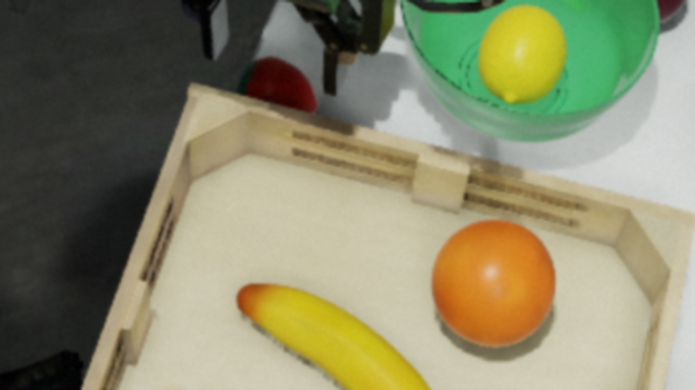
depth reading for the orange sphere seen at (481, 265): 35.5 in
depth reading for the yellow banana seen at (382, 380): 35.6 in
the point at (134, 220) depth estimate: 71.5 in
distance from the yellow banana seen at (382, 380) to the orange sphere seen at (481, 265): 3.2 in
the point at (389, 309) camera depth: 38.0 in
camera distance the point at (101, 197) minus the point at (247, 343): 34.6 in
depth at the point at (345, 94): 40.9 in
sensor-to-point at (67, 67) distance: 75.0 in
